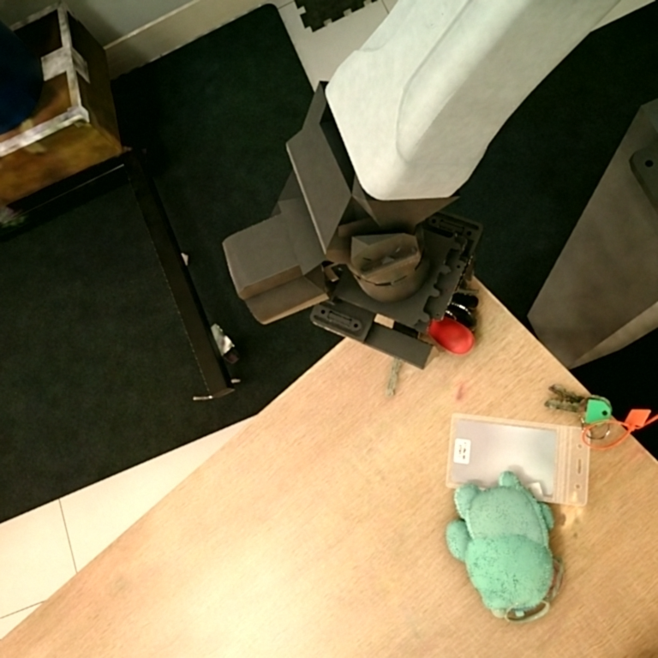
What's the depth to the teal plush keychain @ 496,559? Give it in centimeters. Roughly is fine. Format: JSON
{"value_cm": 46}
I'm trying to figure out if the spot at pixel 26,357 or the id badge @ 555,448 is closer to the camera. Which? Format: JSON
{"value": "id badge @ 555,448"}
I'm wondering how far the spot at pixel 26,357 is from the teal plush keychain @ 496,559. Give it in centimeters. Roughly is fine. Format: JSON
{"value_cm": 140}
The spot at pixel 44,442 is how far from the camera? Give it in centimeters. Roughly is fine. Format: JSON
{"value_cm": 146}
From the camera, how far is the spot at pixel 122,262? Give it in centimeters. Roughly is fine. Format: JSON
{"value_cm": 151}
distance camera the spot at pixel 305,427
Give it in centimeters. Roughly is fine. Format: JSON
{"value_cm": 56}
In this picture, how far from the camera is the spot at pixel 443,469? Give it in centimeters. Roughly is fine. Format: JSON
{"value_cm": 53}
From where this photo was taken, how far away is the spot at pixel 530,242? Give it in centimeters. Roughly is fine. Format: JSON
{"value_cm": 130}
